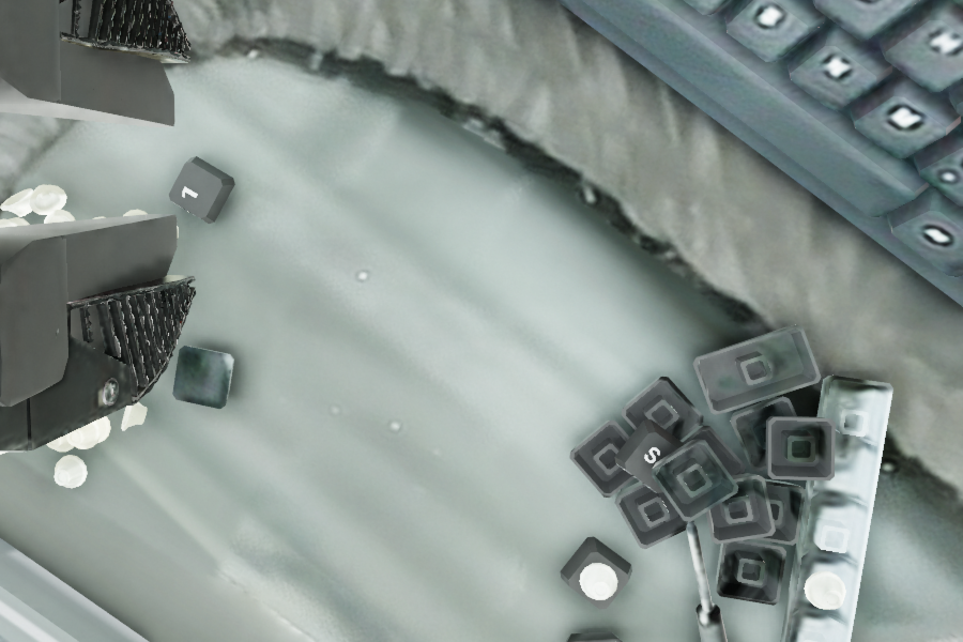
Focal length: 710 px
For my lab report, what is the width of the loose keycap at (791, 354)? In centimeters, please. Around 1.8 centimeters, I'd say.
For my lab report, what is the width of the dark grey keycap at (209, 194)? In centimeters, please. Around 1.6 centimeters, I'd say.
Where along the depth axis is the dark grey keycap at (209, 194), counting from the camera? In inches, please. Around 8.6 inches.
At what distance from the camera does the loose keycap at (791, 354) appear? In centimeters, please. I'd say 20.5 centimeters.
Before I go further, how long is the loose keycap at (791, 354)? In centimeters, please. I'd put the loose keycap at (791, 354) at 3.1 centimeters.
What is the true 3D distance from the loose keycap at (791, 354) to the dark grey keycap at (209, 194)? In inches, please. The distance is about 7.0 inches.
